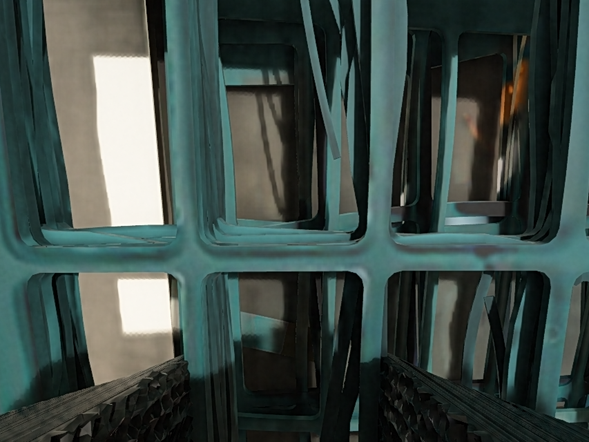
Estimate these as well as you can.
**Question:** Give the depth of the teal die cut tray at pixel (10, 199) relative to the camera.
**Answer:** 84 mm

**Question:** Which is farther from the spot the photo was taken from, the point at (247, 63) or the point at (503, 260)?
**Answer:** The point at (247, 63)

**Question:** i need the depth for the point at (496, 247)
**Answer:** 79 mm

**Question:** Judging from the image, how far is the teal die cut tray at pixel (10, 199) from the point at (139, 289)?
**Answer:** 78 mm

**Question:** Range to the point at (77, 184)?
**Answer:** 145 mm

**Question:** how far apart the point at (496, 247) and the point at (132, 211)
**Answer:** 133 mm

